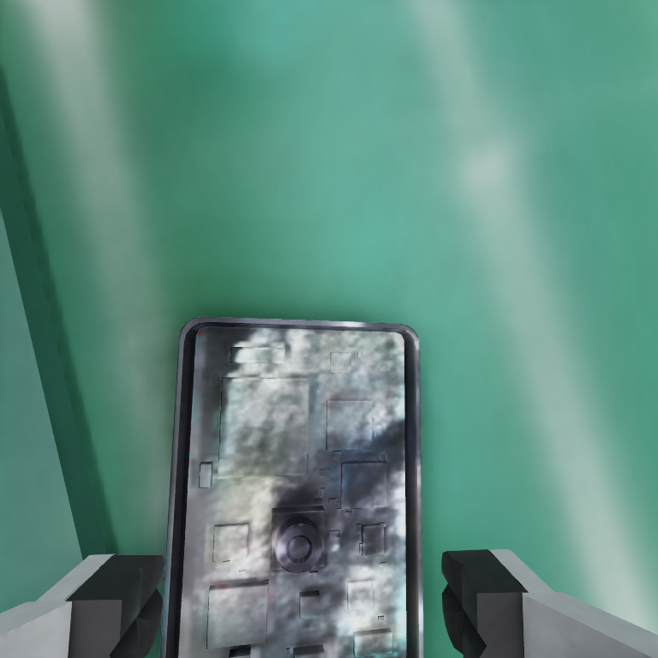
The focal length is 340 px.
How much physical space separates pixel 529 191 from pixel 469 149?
0.03m

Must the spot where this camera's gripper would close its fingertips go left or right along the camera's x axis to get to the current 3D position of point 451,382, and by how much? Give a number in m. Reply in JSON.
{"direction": "right", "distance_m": 0.053}

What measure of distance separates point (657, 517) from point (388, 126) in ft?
0.64

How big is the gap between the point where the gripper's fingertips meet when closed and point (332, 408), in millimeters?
46

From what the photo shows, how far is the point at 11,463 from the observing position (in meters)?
0.10

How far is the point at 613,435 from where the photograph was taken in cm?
14.3

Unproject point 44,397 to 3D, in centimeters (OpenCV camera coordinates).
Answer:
(-8.3, 2.0, 10.0)

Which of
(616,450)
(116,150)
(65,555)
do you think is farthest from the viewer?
(616,450)

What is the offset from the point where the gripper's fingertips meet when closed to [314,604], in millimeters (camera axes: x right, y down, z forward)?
(1, 25, 25)

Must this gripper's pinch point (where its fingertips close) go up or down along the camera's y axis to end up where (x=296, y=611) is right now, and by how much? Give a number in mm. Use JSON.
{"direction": "down", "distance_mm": 28}

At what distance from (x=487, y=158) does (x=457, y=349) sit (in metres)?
0.08

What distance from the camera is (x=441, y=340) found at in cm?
13.5

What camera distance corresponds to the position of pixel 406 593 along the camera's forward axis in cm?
11.5

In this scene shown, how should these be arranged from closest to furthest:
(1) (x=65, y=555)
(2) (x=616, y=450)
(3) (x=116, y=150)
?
(1) (x=65, y=555) < (3) (x=116, y=150) < (2) (x=616, y=450)

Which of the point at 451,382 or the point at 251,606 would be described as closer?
the point at 251,606

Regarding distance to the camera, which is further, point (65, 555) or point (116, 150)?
point (116, 150)

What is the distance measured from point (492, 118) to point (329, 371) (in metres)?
0.13

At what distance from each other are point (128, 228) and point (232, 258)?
0.04m

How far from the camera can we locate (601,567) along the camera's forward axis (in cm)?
13.7

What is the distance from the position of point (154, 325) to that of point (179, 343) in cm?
2.2

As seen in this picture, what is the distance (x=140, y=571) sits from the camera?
68 mm

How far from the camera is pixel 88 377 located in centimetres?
11.4

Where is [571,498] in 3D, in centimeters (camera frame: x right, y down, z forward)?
(9.7, 6.7, 13.8)

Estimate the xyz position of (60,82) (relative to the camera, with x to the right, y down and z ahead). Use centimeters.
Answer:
(-9.5, -8.7, 12.1)

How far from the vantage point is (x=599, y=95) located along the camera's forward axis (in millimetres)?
160

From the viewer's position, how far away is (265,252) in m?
0.13
